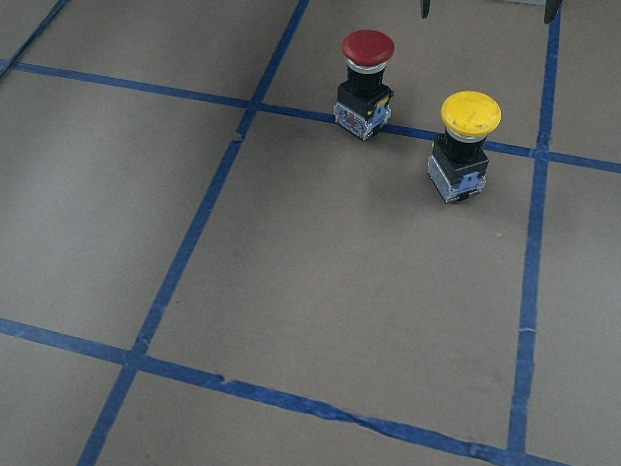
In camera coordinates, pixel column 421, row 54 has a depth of 0.547 m.
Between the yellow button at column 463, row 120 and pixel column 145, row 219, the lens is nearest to the yellow button at column 463, row 120.
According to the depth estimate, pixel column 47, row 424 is 0.365 m from the camera.
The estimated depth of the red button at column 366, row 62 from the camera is 0.425 m.
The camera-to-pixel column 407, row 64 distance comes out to 0.540 m.
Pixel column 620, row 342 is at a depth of 0.382 m.
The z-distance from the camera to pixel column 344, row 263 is 0.423 m.
